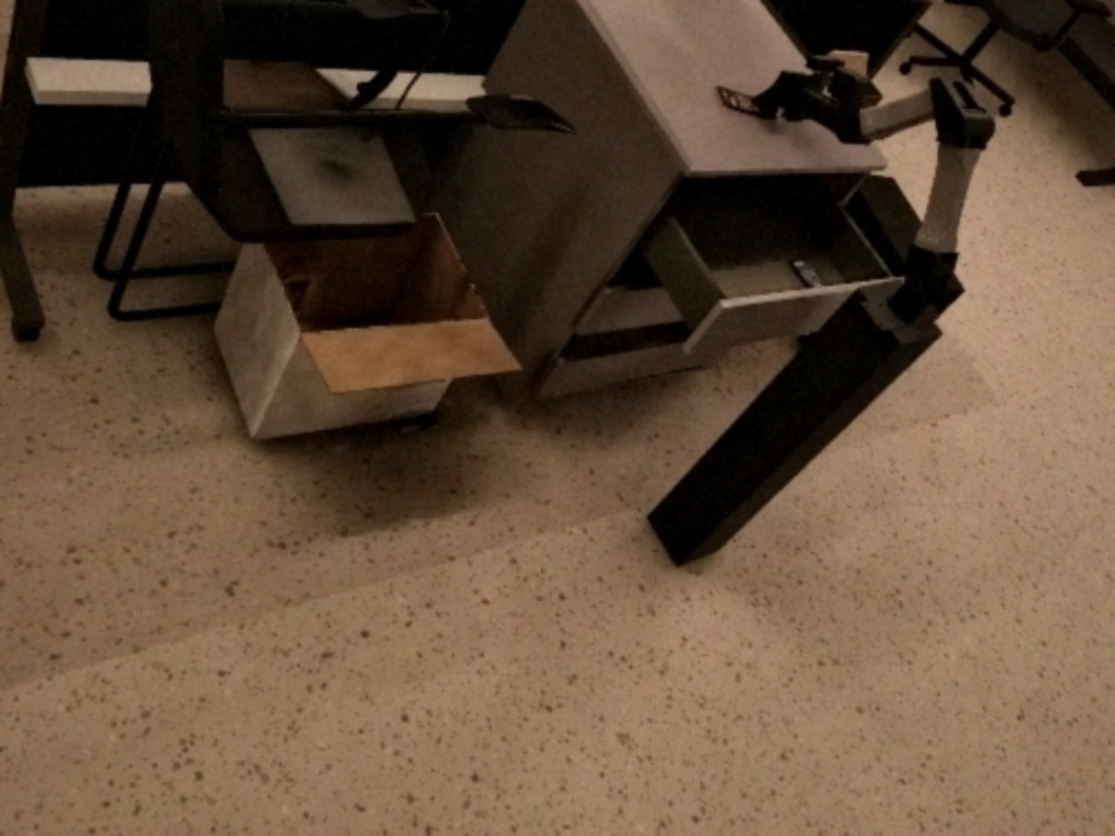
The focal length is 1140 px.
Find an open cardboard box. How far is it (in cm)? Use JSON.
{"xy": [382, 355], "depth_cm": 214.0}
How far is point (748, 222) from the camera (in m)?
2.561
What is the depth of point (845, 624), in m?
2.791
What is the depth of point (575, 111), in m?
2.390
